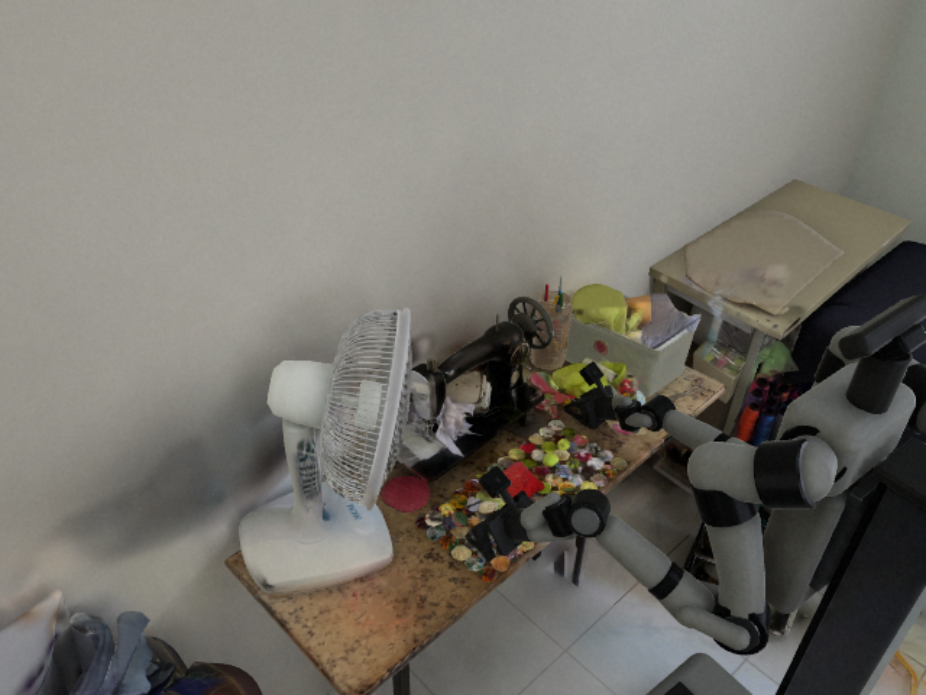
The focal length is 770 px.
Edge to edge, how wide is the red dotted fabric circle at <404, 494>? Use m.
Approx. 0.10 metres.
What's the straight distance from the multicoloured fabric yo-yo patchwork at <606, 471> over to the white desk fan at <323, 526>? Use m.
Approx. 0.62 metres.
